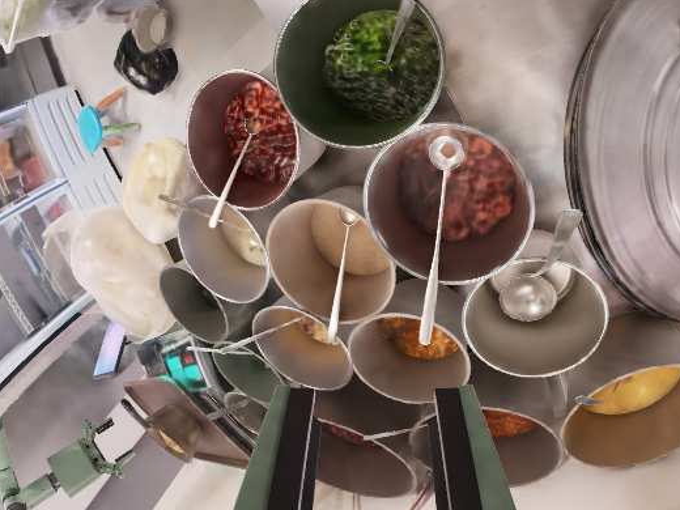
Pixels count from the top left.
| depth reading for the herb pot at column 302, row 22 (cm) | 24.3 |
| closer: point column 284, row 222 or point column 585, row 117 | point column 585, row 117 |
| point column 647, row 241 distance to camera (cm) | 24.6 |
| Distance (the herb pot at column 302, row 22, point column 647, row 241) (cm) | 36.6 |
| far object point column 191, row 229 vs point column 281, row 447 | point column 191, row 229 |
